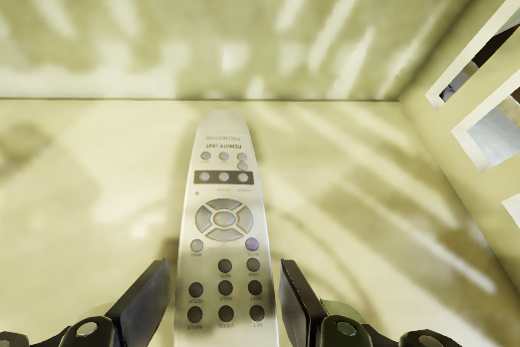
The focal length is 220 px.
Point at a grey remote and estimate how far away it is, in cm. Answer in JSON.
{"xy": [228, 324], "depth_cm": 9.6}
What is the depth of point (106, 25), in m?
0.149
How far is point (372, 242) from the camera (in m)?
0.133
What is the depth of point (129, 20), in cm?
14.7
